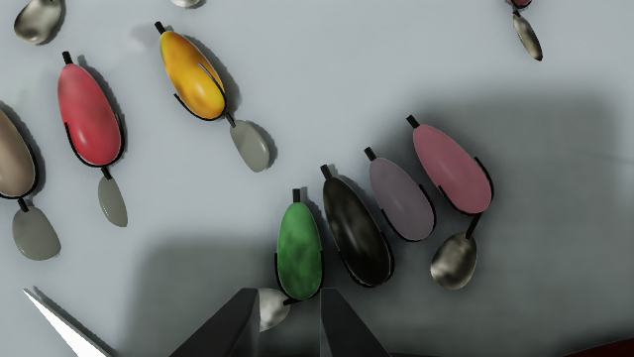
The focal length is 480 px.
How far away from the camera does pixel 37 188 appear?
0.150m

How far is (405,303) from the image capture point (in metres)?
0.146

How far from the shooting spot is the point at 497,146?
0.492 ft

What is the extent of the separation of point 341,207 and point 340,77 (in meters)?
0.042

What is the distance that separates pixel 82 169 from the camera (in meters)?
0.151

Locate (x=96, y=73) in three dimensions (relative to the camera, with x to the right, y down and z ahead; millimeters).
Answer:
(-70, -33, 153)

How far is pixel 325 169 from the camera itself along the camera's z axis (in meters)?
0.144

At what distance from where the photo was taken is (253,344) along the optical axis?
105mm

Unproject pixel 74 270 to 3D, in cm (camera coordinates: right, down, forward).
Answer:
(-7.4, 2.8, 14.8)

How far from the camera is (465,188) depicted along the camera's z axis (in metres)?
0.138

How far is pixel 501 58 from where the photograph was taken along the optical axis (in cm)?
15.2

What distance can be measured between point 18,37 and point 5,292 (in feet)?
0.261

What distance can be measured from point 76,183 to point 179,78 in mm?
47

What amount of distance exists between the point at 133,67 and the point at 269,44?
0.145ft
